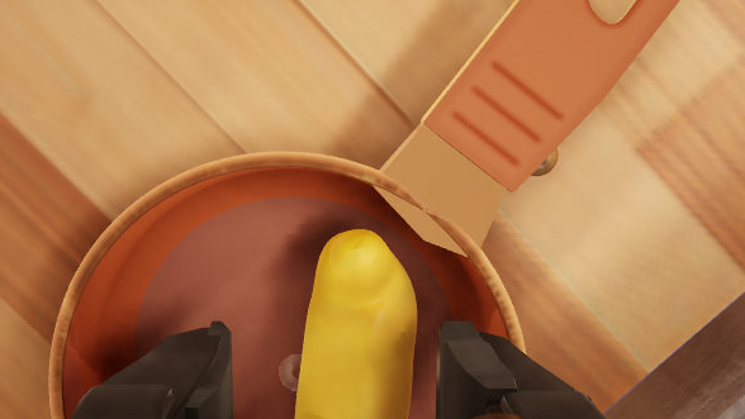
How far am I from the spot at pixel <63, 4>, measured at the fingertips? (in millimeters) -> About 94 millimeters
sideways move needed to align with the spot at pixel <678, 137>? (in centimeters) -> 7.1 centimeters right
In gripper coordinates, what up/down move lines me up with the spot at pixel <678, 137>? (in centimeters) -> 4.5 centimeters up
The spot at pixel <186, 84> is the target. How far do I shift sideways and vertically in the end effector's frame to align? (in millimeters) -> 31 millimeters left / 56 millimeters up
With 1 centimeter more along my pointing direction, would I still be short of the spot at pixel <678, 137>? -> Yes
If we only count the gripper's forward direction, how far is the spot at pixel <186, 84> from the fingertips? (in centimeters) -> About 2.3 centimeters
